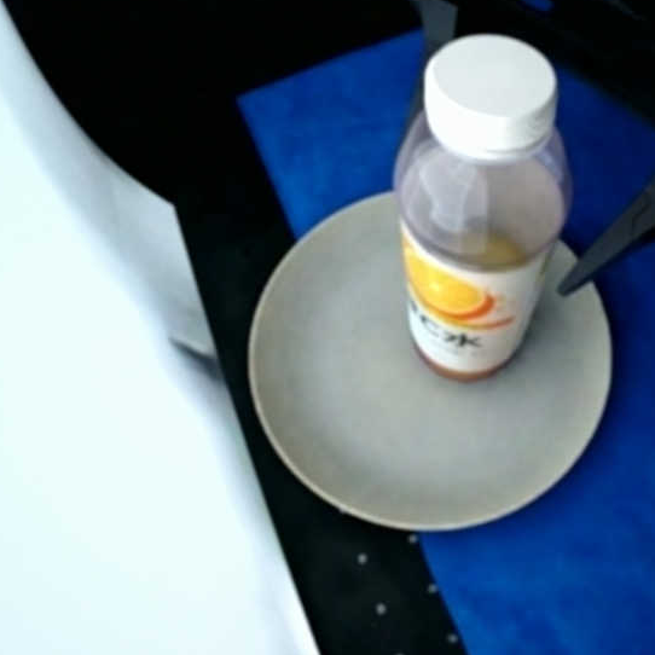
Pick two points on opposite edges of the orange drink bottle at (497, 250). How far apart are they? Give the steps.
Actual size ~ 5.9 cm
Edges: (402, 239), (552, 257)
Apparent size = sqrt((552 - 402)**2 + (257 - 239)**2) = 151 px
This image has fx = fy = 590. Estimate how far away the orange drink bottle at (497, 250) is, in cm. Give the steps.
Depth = focal length * actual size / apparent size = 590 * 5.9 / 151 = 23.1 cm
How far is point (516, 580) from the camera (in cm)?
27.8
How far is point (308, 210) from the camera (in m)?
0.395
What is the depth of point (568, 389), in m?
0.304
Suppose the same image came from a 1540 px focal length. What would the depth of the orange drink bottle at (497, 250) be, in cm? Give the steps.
Depth = focal length * actual size / apparent size = 1540 * 5.9 / 151 = 60.2 cm
